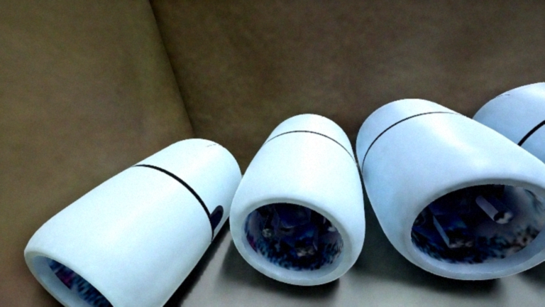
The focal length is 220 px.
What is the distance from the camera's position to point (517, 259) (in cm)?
8.7

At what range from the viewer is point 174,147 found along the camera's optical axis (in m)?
0.141

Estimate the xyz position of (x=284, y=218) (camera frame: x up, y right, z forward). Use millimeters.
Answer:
(-34, 6, 112)

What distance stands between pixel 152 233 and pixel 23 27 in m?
0.123

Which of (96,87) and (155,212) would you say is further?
(96,87)

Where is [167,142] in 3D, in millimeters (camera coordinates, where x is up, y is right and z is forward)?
(10, -94, 195)

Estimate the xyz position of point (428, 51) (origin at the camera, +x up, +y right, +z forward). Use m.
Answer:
(0.079, 0.121, 0.169)

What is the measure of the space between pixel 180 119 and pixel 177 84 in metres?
0.034

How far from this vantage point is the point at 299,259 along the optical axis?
11.4 cm

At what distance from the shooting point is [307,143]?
109 millimetres

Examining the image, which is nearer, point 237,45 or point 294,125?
point 294,125

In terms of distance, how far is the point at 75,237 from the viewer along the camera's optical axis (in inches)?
3.18

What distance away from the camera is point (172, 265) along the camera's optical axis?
0.098m

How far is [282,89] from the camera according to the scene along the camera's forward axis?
199mm

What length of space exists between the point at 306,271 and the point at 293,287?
19 millimetres

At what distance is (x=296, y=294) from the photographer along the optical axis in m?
0.114

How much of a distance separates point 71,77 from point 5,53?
2.6 cm

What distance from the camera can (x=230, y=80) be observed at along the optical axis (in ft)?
0.663

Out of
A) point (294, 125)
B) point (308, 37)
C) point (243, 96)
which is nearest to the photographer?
point (294, 125)

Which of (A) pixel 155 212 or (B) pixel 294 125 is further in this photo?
(B) pixel 294 125

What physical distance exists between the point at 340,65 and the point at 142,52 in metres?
0.162

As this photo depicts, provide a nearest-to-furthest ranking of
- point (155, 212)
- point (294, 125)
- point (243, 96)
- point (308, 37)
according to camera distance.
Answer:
1. point (155, 212)
2. point (294, 125)
3. point (308, 37)
4. point (243, 96)

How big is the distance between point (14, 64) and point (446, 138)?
0.201 m
